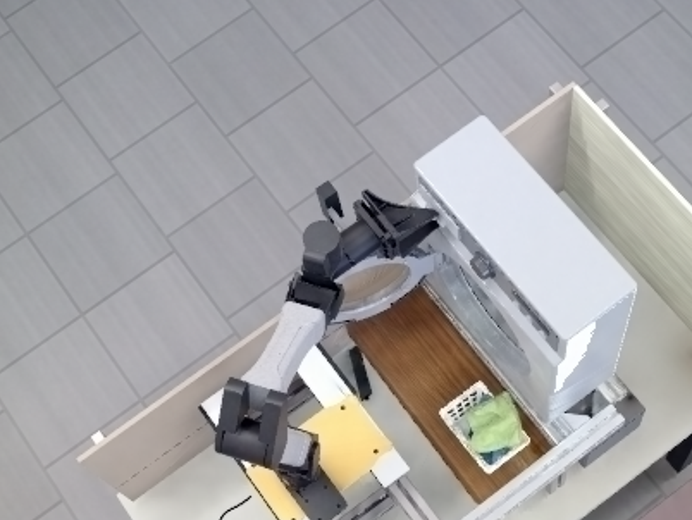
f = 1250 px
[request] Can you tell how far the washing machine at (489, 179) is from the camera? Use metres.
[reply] 1.9
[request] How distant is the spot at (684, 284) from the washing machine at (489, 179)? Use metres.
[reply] 0.6
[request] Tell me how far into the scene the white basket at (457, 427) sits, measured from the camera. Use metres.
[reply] 2.3
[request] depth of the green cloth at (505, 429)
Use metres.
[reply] 2.2
